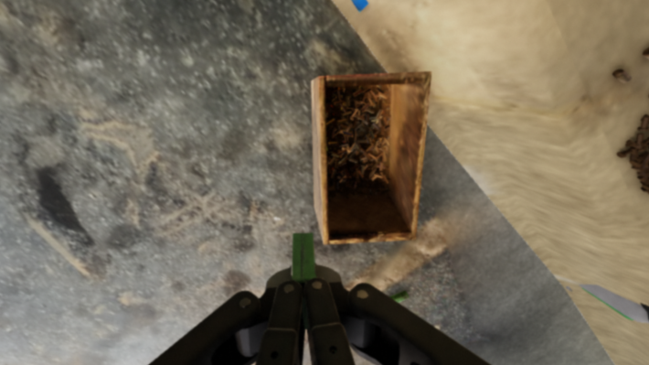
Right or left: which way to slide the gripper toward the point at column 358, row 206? right
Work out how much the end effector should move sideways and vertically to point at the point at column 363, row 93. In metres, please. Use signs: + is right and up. 0.076, 0.088
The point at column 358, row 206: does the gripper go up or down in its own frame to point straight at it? down
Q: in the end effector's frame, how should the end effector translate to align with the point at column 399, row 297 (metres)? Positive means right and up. 0.166, -0.246
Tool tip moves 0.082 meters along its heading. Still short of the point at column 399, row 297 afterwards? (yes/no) Yes
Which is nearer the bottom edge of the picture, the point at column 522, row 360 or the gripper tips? The point at column 522, row 360
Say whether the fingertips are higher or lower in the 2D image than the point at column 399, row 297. Higher
